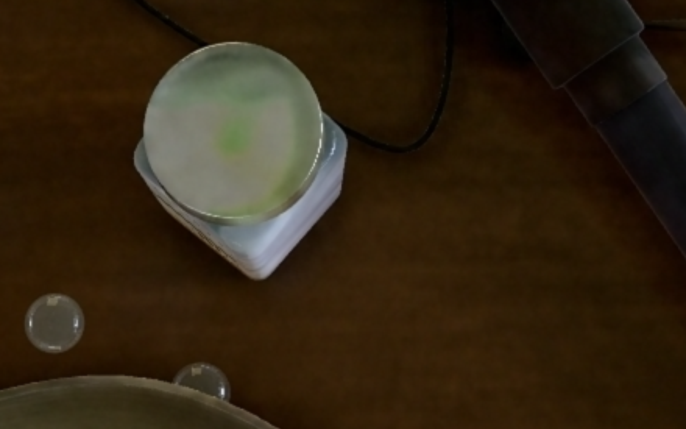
Of the point at (304, 95) and the point at (318, 233), the shallower in depth is the point at (304, 95).
Taking depth into account, the point at (318, 233) and the point at (339, 30) are 6.8 cm apart.
The range from the camera to the point at (415, 58) is 38.7 cm.
